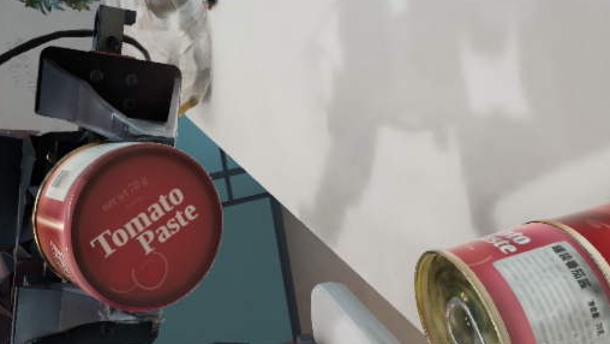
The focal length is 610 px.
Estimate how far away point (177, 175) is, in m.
0.193
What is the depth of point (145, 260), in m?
0.187
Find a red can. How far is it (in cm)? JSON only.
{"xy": [139, 203], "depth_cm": 18.6}
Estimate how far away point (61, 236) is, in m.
0.177
